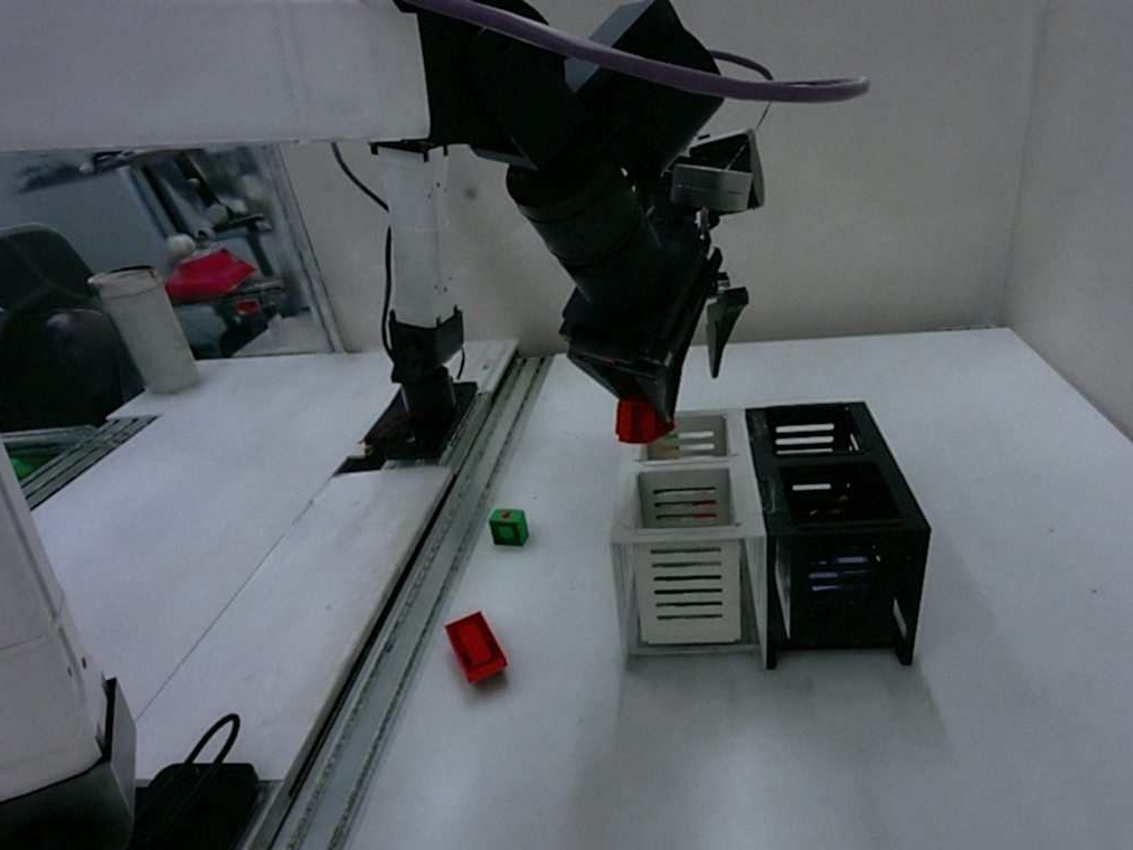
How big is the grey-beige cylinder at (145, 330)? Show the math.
True span: about 20.3 cm
Edge pixels: (119, 268), (172, 392)
Span in the image = sqrt((172 - 119)^2 + (392 - 268)^2) = 135 px
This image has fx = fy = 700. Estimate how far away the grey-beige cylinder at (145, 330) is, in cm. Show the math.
Distance from the camera = focal length * true span / span in the image = 700 * 20.3 / 135 = 105.3 cm
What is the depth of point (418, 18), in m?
0.277
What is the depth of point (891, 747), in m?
0.473
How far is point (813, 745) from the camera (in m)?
0.480
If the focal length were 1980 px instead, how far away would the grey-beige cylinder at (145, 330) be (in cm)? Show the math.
Distance from the camera = focal length * true span / span in the image = 1980 * 20.3 / 135 = 297.7 cm
